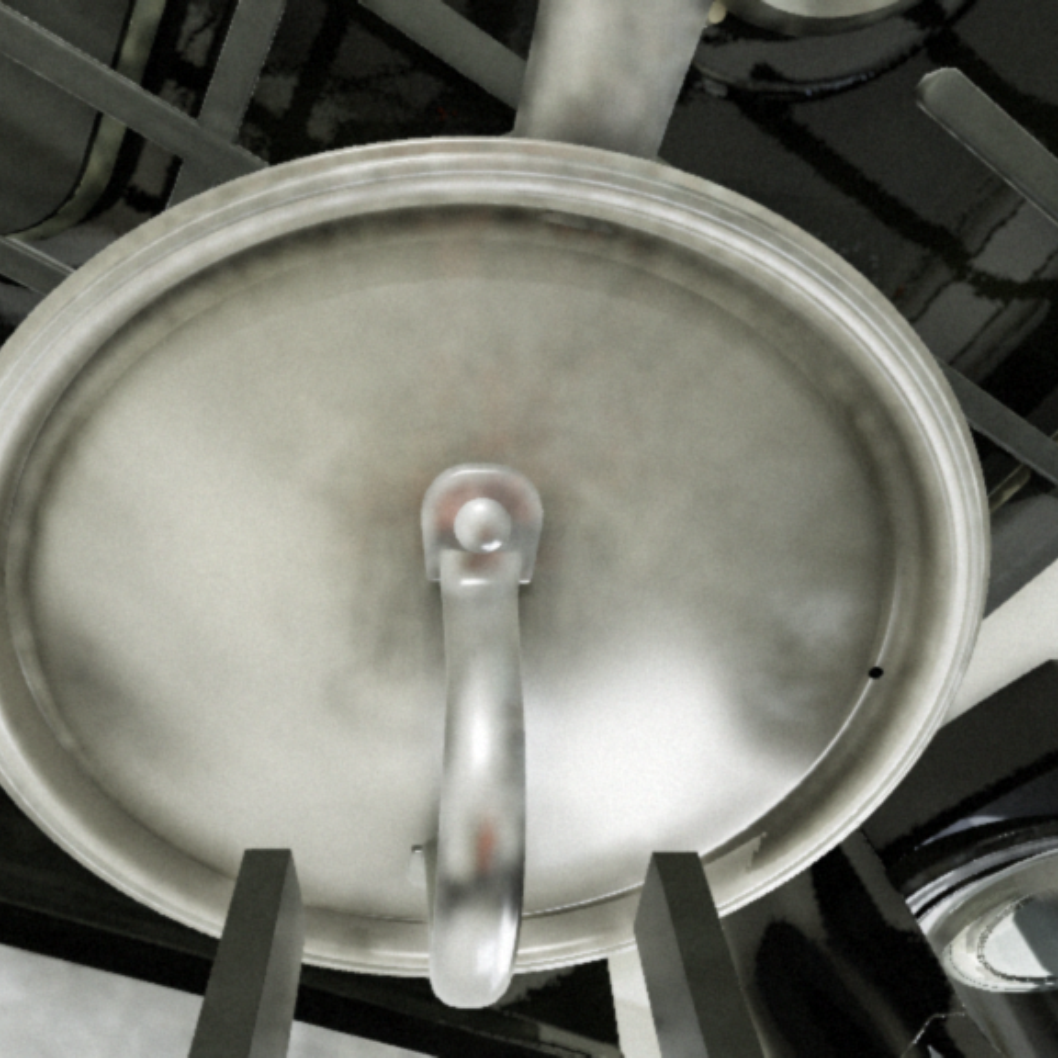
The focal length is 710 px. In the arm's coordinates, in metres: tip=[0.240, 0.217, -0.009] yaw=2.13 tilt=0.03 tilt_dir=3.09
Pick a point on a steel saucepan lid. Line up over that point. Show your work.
Steel saucepan lid: pixel (506, 627)
Going straight down, the gripper lands at: (462, 751)
Offset right in the picture ≈ 0.006 m
Offset up in the picture ≈ 0.038 m
Picture right, in the arm's axes = (cos(yaw), sin(yaw)) = (cos(2.13), sin(2.13)) = (-0.531, 0.848)
Picture up, in the arm's axes = (-sin(yaw), cos(yaw)) = (-0.848, -0.531)
Move = offset right × picture right + offset up × picture up = 0.006 × (-0.531, 0.848) + 0.038 × (-0.848, -0.531) = (-0.035, -0.015) m
New position = tip + move = (0.240, 0.217) + (-0.035, -0.015) = (0.205, 0.202) m
Length of the move = √((-0.035)² + (-0.015)²) = 0.038 m
Lined up before moving (within 0.02 m)? 0.038 ≥ 0.02, so no
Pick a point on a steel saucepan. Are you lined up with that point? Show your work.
Steel saucepan: pixel (13, 733)
Going straight down, the gripper lands at: (462, 751)
Offset right in the picture ≈ -0.090 m
Offset up in the picture ≈ -0.004 m
Picture right, in the arm's axes = (cos(yaw), sin(yaw)) = (cos(2.13), sin(2.13)) = (-0.531, 0.848)
Picture up, in the arm's axes = (-sin(yaw), cos(yaw)) = (-0.848, -0.531)
Move = offset right × picture right + offset up × picture up = -0.090 × (-0.531, 0.848) + (-0.004) × (-0.848, -0.531) = (0.051, -0.074) m
New position = tip + move = (0.240, 0.217) + (0.051, -0.074) = (0.291, 0.143) m
Length of the move = √(0.051² + (-0.074)²) = 0.090 m
Lined up (within 0.02 m)? 0.090 ≥ 0.02, so no
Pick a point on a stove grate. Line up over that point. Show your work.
Stove grate: pixel (81, 76)
Going straight down, the gripper lands at: (462, 751)
Offset right in the picture ≈ -0.087 m
Offset up in the picture ≈ 0.111 m
Picture right, in the arm's axes = (cos(yaw), sin(yaw)) = (cos(2.13), sin(2.13)) = (-0.531, 0.848)
Picture up, in the arm's axes = (-sin(yaw), cos(yaw)) = (-0.848, -0.531)
Move = offset right × picture right + offset up × picture up = -0.087 × (-0.531, 0.848) + 0.111 × (-0.848, -0.531) = (-0.048, -0.133) m
New position = tip + move = (0.240, 0.217) + (-0.048, -0.133) = (0.192, 0.084) m
Length of the move = √((-0.048)² + (-0.133)²) = 0.141 m
Lined up before moving (within 0.02 m)? 0.141 ≥ 0.02, so no
